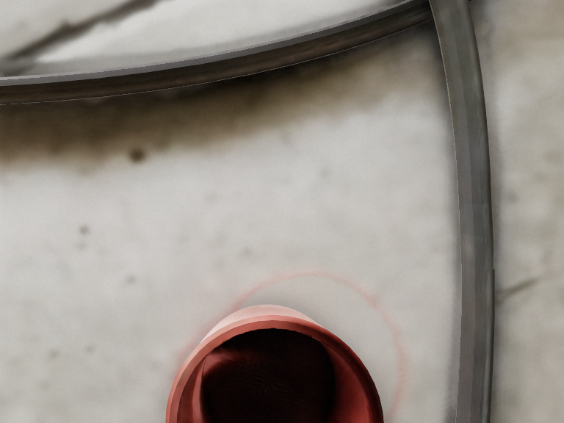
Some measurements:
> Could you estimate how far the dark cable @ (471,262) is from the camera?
It's roughly 11.1 cm from the lens.
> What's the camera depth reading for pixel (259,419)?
11.2 cm or so.
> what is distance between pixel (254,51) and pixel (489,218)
Straight line: 6.7 cm.
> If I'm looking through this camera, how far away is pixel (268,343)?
Depth: 11.3 cm.
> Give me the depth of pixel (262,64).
Roughly 11.2 cm from the viewpoint.
